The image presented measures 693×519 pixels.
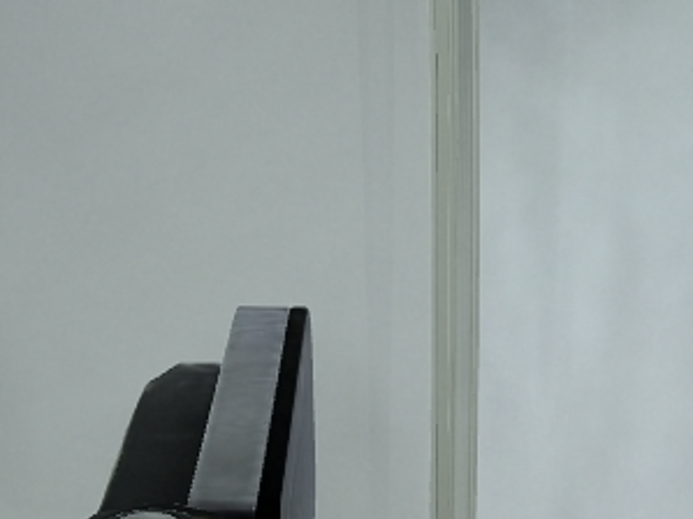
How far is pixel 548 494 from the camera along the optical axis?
0.239m

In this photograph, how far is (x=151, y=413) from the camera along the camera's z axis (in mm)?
135

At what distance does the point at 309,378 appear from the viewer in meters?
0.145

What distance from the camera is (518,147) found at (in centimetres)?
22.2

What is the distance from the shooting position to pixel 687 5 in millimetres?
210

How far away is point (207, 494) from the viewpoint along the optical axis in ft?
0.377

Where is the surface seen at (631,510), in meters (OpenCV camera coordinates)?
(0.040, 0.036, 0.237)

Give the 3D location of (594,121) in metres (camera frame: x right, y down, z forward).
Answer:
(0.032, -0.018, 0.218)

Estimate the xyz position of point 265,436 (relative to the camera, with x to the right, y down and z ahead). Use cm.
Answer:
(-0.6, 1.3, 12.3)

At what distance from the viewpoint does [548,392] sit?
0.233 meters

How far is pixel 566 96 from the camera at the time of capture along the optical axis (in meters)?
0.217

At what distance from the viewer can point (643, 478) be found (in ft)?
0.770

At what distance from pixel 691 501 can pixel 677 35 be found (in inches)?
2.63
